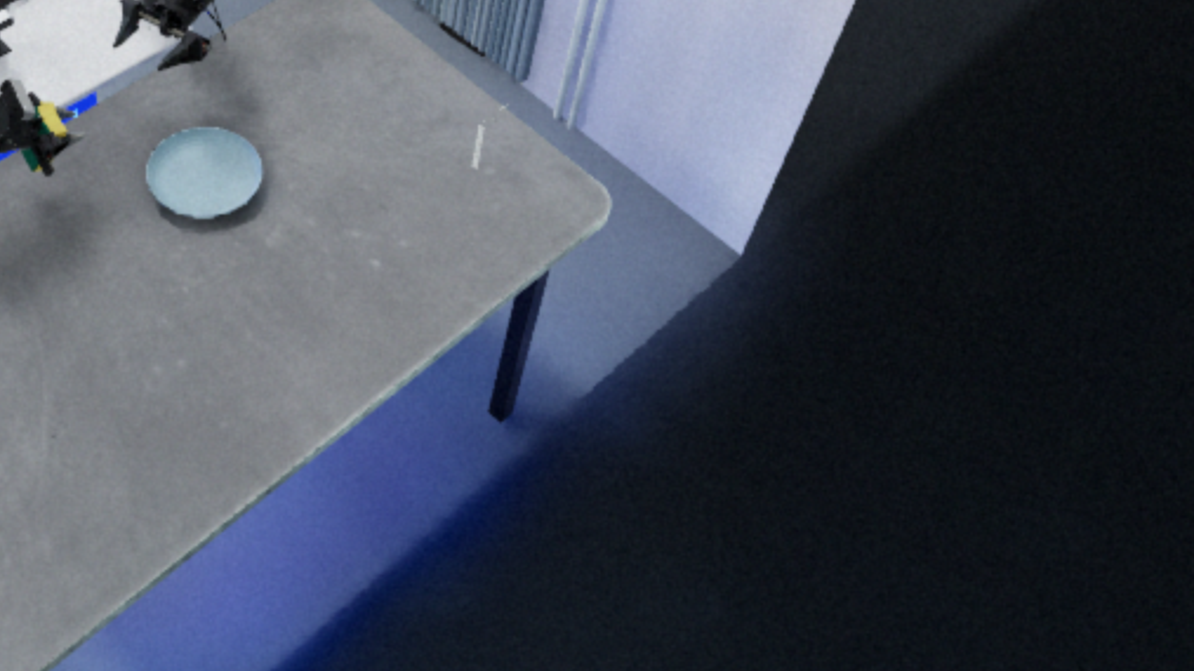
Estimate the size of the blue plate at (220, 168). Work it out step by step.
Real size ≈ 19.5 cm
Opposite edges: (146, 173), (261, 173)
Size in the image = 261 - 146 = 115 px
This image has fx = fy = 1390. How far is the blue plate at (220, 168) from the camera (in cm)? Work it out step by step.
Depth = focal length · real size / size in the image = 1390 · 19.5 / 115 = 235.7 cm
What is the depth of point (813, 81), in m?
2.881
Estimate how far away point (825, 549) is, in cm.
292.8
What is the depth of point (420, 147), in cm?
247.5
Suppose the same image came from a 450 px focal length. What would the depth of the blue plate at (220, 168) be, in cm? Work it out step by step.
Depth = focal length · real size / size in the image = 450 · 19.5 / 115 = 76.3 cm
